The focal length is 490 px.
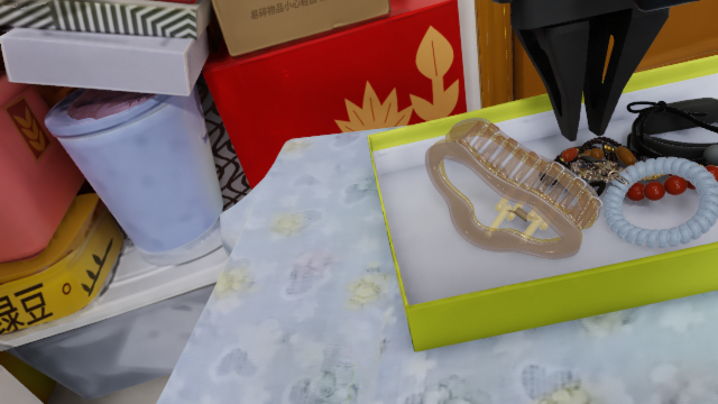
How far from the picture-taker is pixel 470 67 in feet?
3.281

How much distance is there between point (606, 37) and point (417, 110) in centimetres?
54.4

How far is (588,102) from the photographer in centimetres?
29.6

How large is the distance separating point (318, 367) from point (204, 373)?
6.0cm

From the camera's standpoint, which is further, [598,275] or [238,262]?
[238,262]

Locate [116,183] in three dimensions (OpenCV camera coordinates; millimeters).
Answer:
(-337, -26, 679)

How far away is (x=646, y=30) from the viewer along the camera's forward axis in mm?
242

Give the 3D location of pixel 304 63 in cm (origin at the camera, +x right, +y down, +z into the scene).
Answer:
(-8.2, -20.9, 73.7)

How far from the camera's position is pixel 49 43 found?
57.3cm

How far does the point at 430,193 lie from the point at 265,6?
493 millimetres

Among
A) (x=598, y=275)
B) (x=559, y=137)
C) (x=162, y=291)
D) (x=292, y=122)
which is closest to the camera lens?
(x=598, y=275)

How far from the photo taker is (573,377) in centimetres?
20.6

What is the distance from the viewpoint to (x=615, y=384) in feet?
0.656

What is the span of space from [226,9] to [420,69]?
308mm

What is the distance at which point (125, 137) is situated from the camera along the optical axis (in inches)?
24.98

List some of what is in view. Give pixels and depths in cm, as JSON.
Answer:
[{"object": "blue spiral hair tie", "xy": [695, 174], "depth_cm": 24.4}, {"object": "rose gold hair clip", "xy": [585, 172], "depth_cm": 29.0}, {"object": "black cord hair tie", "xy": [645, 111], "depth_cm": 30.8}, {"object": "red bead bracelet", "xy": [652, 193], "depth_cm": 26.0}]

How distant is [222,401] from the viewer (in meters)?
0.232

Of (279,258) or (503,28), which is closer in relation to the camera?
(279,258)
